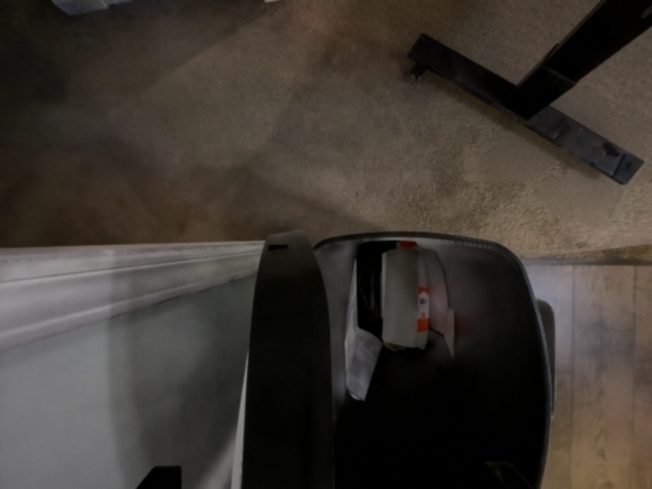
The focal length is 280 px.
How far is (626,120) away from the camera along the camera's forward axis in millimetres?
772

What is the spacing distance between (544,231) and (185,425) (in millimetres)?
988

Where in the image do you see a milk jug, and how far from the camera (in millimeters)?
[413, 293], 626 millimeters

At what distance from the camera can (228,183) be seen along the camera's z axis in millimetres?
984

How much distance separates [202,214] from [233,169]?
0.198 meters

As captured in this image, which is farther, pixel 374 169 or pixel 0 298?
pixel 374 169

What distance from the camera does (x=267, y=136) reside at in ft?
3.130

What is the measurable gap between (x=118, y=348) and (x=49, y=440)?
0.079m

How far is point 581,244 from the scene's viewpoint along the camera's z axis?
80.3 cm

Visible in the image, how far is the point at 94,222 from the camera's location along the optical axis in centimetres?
108.6

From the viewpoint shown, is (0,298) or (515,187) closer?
(0,298)

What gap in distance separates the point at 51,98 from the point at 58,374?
4.657 ft

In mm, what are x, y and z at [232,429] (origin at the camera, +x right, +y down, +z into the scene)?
(-171, 336, 504)

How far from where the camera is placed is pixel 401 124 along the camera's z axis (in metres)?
0.877

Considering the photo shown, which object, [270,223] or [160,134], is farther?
[160,134]

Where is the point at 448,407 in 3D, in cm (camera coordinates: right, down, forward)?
(23.6, 31.3, 53.3)

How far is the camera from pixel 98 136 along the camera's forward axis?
3.518 ft

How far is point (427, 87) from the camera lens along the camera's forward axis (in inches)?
33.88
